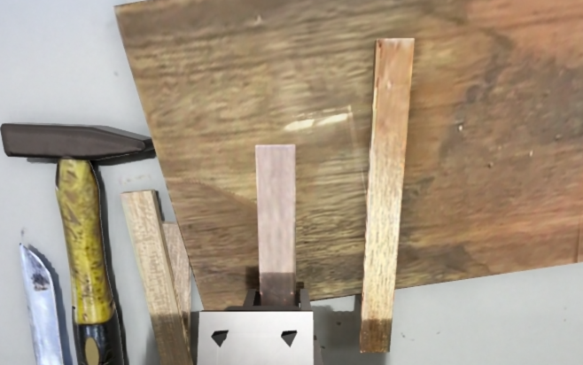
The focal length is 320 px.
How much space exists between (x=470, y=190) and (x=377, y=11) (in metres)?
0.119

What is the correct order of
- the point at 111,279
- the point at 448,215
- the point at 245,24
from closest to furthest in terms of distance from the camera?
the point at 245,24, the point at 448,215, the point at 111,279

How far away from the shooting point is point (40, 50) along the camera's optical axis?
20.6 centimetres

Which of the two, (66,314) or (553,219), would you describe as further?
(66,314)

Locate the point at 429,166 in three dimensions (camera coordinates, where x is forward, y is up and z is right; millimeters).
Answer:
(196, 9, 84)

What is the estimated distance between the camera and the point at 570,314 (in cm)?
24.4

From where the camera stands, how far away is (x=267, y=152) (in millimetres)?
155

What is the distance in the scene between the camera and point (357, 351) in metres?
0.252

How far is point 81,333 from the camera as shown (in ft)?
0.729

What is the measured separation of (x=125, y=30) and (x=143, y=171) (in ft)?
0.284

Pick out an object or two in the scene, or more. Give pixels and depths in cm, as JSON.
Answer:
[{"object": "pale pink wood strip", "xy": [276, 258], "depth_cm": 16.7}]

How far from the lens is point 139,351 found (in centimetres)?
25.4

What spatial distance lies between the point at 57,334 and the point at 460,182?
0.304m

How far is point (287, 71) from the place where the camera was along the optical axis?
18.5cm

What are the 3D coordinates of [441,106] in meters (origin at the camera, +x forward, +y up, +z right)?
(0.188, 0.043, 0.087)

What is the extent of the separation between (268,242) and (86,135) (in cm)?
12.9

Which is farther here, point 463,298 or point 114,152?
point 463,298

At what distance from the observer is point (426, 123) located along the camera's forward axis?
190 mm
